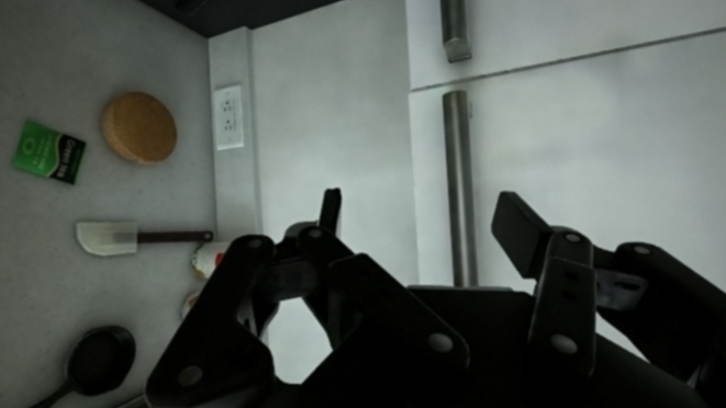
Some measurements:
* **pixel [567, 129] forward offset from the gripper tips along the gripper's pointing direction:** 7.4 cm
* **hand lateral shift for pixel [567, 129]:** Right 10.9 cm
